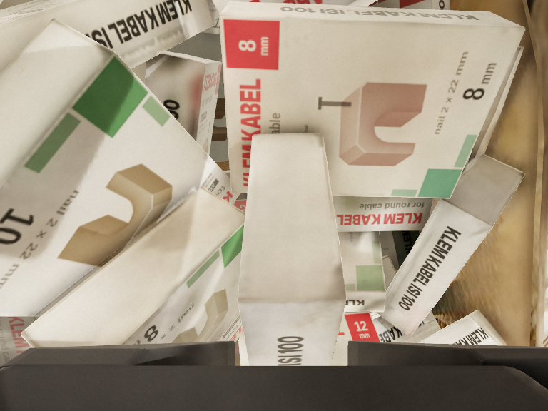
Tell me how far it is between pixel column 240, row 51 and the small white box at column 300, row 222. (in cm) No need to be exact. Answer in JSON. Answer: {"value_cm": 6}
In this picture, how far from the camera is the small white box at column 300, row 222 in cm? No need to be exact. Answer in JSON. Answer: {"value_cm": 9}
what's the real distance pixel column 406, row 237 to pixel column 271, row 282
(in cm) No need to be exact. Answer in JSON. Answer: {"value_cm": 19}
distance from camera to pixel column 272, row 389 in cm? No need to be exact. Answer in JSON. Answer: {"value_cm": 4}
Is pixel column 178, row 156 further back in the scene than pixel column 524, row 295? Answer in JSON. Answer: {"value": false}
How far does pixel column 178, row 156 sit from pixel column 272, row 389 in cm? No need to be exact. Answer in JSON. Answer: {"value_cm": 8}
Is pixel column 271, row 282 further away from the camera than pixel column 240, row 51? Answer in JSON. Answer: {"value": false}
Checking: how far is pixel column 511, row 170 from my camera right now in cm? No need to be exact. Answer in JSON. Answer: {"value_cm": 18}
